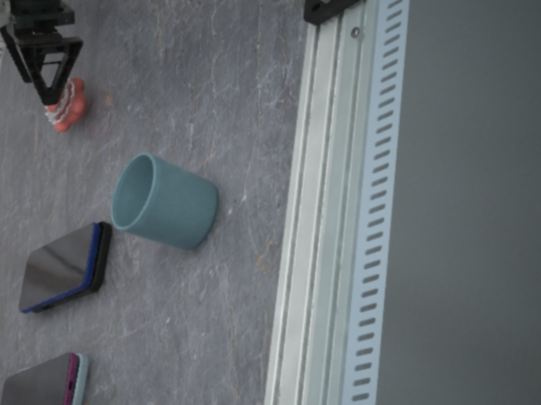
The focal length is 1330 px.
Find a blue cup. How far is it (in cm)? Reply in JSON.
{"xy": [152, 213], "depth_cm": 114.5}
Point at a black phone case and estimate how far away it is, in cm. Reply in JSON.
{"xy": [106, 231], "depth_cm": 133.8}
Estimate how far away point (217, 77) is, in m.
1.26
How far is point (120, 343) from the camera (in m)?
1.25
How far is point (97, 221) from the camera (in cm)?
138.4
